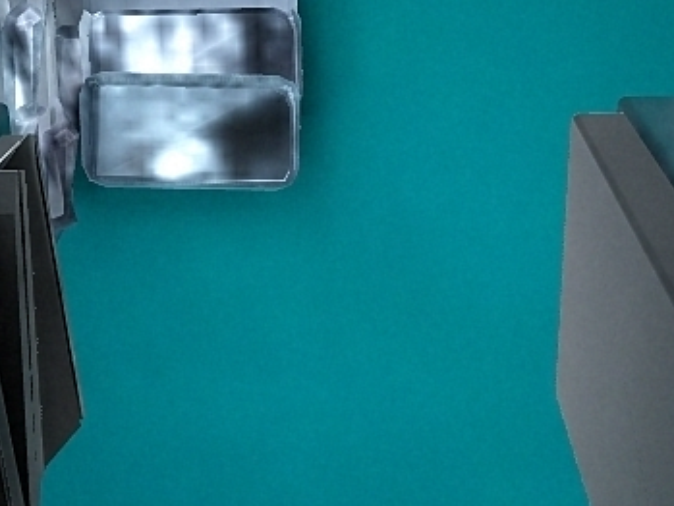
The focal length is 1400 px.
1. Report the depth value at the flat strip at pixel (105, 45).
15.2cm
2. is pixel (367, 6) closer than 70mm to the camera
nope
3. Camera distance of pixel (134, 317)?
17.1cm
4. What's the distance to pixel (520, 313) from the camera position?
17.1cm
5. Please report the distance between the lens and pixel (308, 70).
16.0cm
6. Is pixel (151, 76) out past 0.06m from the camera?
yep
